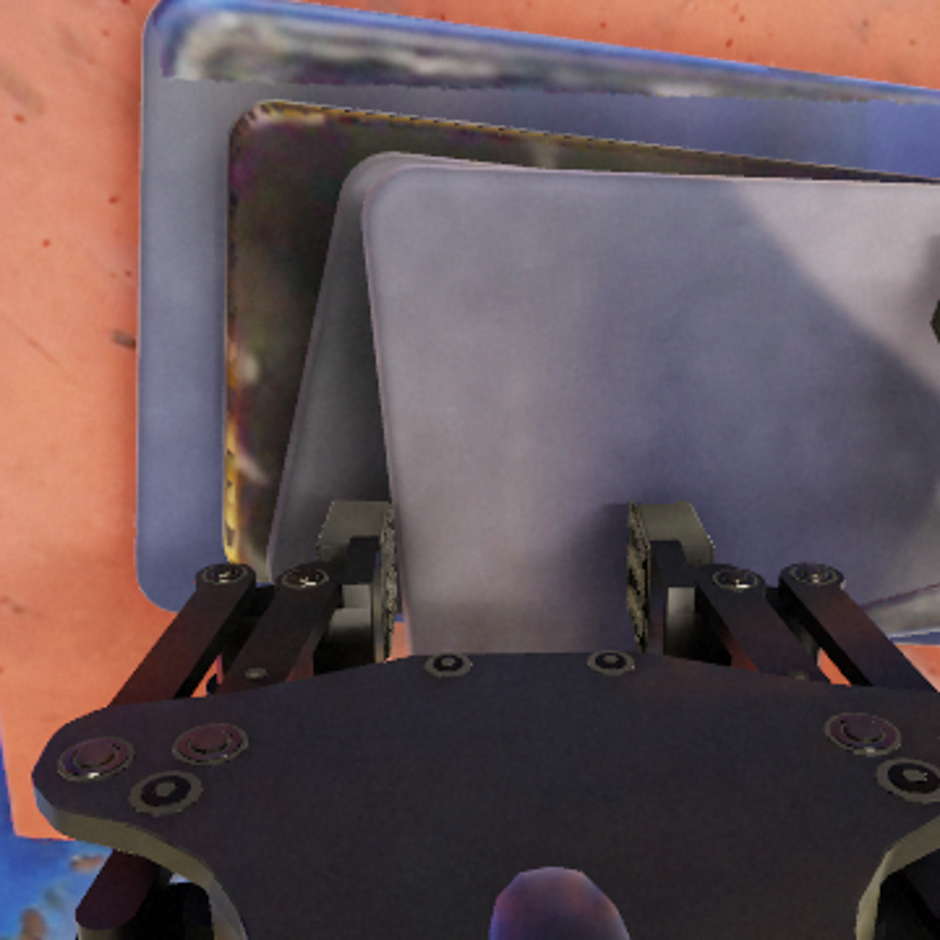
(1) how far do I still have to push forward to be even with the point at <37, 698>
[inches] No need to be exact. Write numbers in words.
Solution: One inch
(2) Check whether the end effector's approach axis comes within 2 inches of the point at <37, 698>. (Y/N)
Solution: N
(3) How far off is the point at <291, 338> from the hand's fingertips? [inches] No need to be exact. Write numbers in words.
Solution: Two inches
(4) Tell me if the tool tip is pointed at the point at <740, 471> with no more than 0.6 inches of miss. (Y/N)
Solution: N
